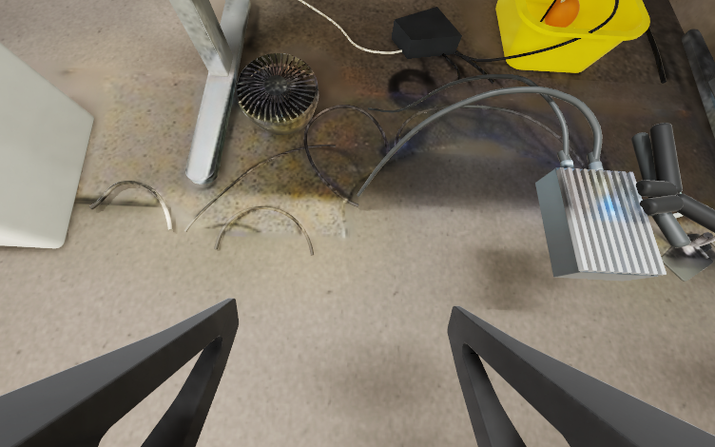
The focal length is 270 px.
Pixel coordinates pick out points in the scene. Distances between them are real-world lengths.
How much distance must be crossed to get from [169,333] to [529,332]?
0.710m

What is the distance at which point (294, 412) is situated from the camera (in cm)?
53.7

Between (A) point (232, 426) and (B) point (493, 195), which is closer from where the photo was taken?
(A) point (232, 426)

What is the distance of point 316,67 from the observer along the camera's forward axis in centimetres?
82.4

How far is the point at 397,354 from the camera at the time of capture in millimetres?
578

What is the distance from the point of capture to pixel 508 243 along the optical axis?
666 millimetres

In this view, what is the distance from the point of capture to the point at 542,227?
0.684 meters

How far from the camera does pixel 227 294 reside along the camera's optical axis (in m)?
0.604

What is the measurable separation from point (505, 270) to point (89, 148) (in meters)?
1.084

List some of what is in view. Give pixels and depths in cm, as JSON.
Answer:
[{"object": "black power supply", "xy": [407, 33], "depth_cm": 79.9}]

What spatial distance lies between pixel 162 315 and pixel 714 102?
1566mm

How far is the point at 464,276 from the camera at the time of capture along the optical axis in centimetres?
63.7

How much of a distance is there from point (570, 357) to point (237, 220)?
806 millimetres

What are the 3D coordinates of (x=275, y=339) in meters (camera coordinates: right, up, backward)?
(-0.173, -0.244, -0.578)

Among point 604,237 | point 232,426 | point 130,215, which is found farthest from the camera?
point 130,215

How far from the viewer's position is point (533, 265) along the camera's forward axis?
25.64 inches

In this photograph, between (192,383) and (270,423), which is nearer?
(192,383)

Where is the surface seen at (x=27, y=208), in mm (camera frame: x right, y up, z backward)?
(-669, 30, -554)
